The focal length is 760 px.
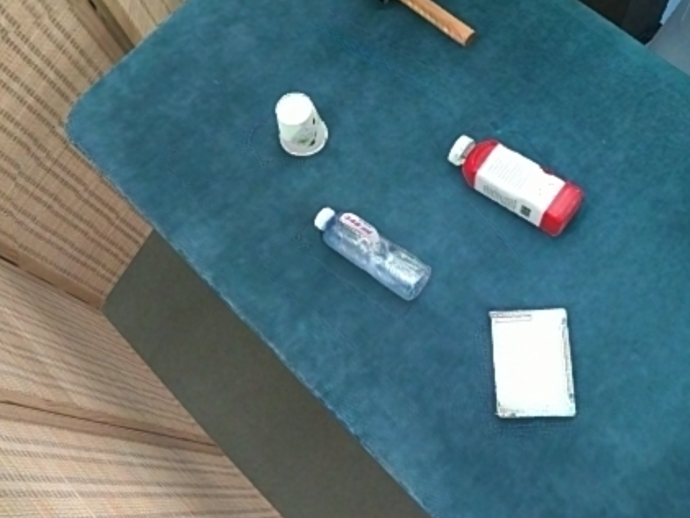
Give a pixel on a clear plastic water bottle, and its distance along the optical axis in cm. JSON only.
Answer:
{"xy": [356, 249], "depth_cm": 106.6}

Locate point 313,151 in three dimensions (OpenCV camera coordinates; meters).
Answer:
(-0.049, -0.166, 1.178)

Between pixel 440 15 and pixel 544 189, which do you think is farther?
pixel 440 15

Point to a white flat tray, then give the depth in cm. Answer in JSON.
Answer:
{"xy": [546, 381], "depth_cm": 102.0}

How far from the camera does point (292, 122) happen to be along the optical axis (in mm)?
1115

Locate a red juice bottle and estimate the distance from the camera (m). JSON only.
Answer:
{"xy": [487, 174], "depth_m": 1.069}

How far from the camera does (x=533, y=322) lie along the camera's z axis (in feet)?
3.44

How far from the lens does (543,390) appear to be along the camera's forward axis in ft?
3.33

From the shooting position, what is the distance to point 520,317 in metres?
1.05

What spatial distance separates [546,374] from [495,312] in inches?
4.18

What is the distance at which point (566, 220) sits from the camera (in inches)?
42.31

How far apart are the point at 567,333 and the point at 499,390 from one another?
4.76 inches

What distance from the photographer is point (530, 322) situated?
3.437 ft

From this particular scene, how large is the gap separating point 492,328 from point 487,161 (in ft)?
0.76

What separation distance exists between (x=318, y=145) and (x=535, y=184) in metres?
0.33

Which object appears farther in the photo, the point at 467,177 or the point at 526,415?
the point at 467,177

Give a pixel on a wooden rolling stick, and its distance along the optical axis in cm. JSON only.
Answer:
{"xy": [448, 20], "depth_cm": 119.2}

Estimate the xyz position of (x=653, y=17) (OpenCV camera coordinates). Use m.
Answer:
(0.586, -0.460, 1.499)

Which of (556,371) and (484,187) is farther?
(484,187)

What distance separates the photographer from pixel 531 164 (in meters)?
1.06

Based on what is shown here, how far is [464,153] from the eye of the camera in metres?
1.10
